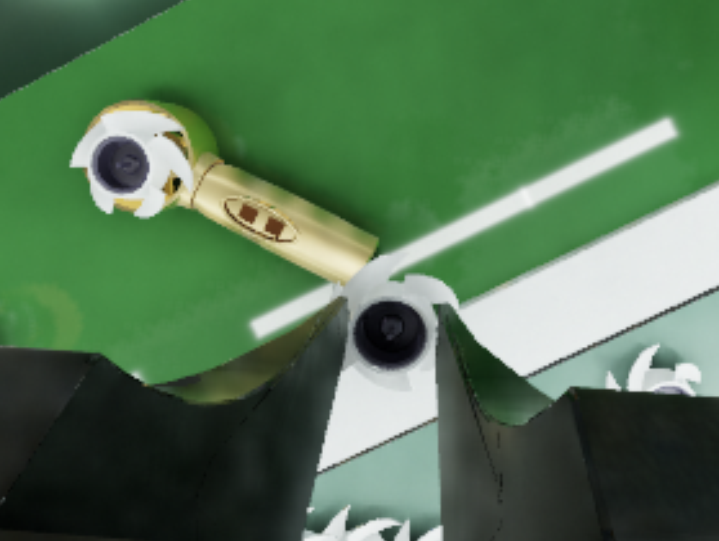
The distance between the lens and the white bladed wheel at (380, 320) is 156 mm.
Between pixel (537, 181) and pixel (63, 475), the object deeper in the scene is pixel (537, 181).
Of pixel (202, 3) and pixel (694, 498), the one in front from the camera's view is pixel (694, 498).
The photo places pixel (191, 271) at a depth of 236 mm.
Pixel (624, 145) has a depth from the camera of 191 mm.
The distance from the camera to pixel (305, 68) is 202 mm.
